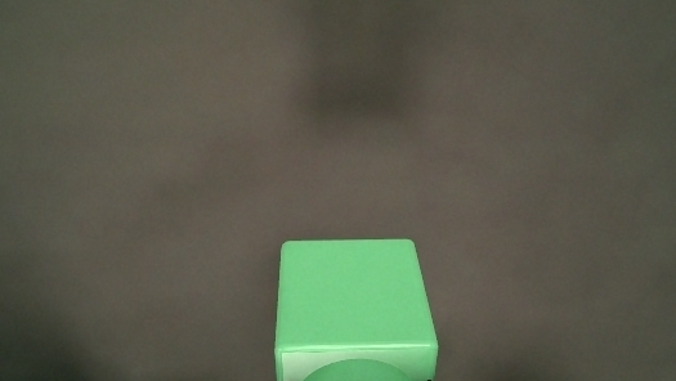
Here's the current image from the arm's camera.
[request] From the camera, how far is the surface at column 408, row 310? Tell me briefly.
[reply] 124 millimeters, roughly.
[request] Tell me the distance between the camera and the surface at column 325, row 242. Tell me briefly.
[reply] Roughly 144 millimeters.
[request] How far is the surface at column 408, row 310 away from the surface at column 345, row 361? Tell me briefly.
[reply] I get 17 millimeters.
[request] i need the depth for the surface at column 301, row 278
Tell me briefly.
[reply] 133 millimeters or so.
